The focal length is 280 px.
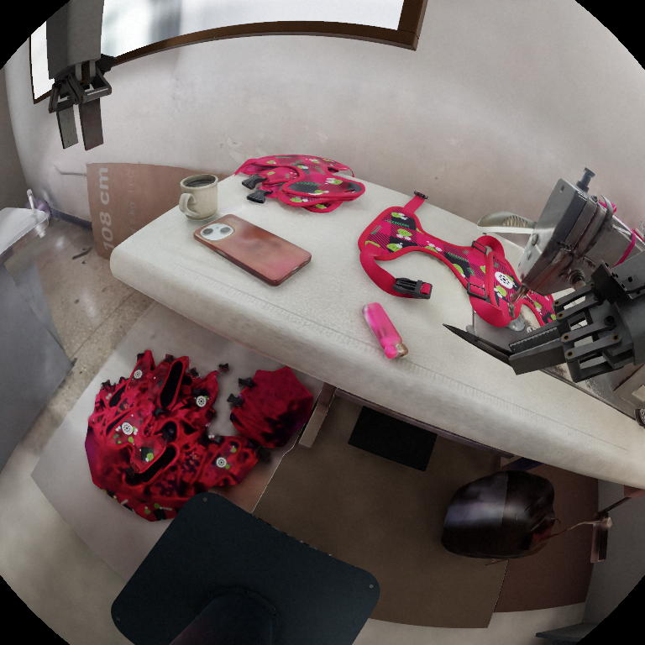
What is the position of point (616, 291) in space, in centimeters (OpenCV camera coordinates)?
(22.9, -2.5, 13.3)

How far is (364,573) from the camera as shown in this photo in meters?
0.48

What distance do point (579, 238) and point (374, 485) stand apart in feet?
3.04

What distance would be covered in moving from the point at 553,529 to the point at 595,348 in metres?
1.34

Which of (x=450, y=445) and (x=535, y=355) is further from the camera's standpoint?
(x=450, y=445)

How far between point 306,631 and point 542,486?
724 millimetres

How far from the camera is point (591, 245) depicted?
202 millimetres

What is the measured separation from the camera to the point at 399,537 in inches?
28.91

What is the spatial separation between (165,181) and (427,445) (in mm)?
1496

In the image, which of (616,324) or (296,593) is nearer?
(616,324)

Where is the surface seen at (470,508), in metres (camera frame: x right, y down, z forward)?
(0.446, 0.559, 0.638)

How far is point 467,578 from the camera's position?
0.62 meters

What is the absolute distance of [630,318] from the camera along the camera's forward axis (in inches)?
4.84

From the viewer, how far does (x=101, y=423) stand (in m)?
0.75

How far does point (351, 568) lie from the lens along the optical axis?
1.599 feet

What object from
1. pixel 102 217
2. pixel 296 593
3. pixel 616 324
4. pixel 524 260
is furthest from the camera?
pixel 102 217

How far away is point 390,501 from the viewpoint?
2.695ft
